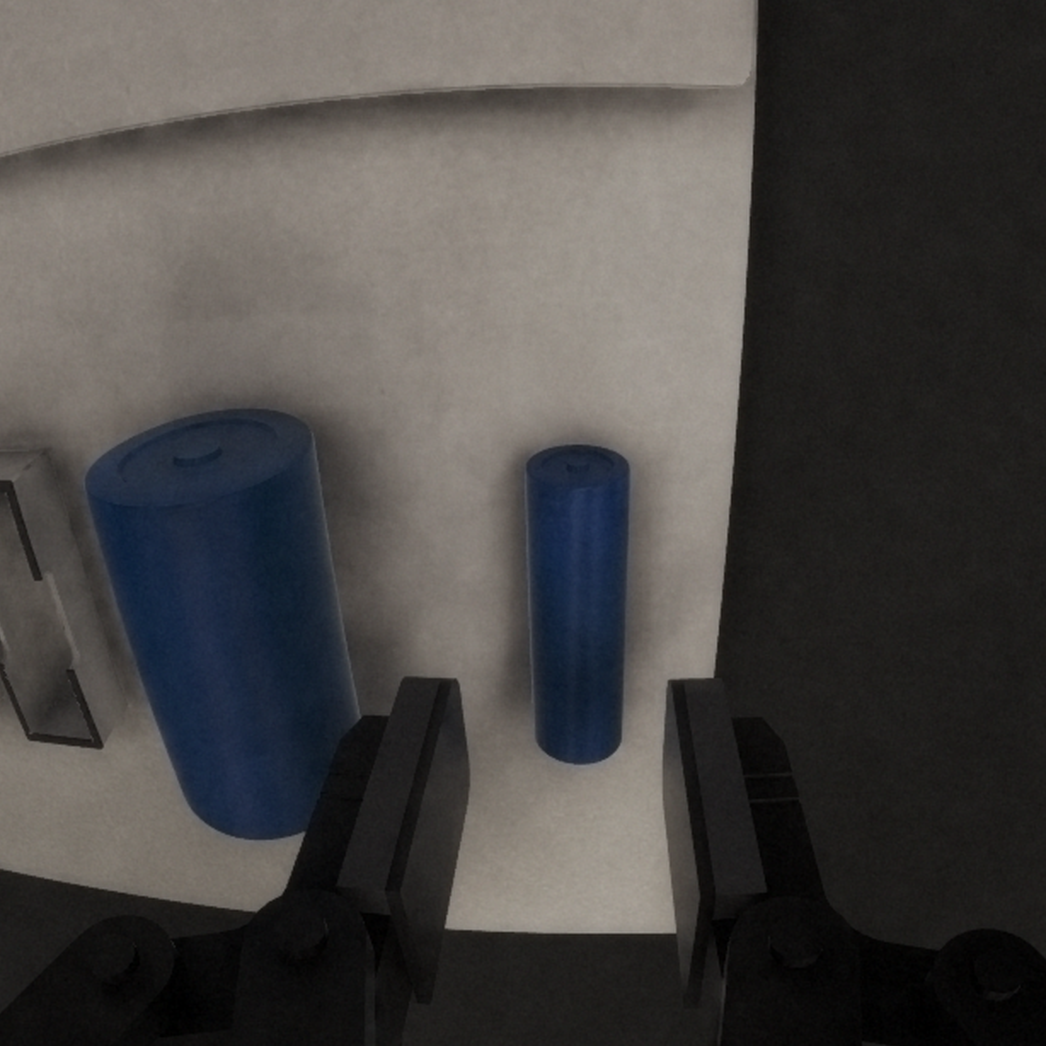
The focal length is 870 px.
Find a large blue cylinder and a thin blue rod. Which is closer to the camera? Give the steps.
Large blue cylinder: pixel (212, 532), depth ≈ 9.8 cm
Thin blue rod: pixel (578, 723), depth ≈ 13.3 cm
Compare the depths: 9.8 < 13.3
Closer to the camera: large blue cylinder
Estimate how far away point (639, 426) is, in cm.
12.5
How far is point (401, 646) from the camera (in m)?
0.144
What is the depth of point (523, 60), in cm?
8.9
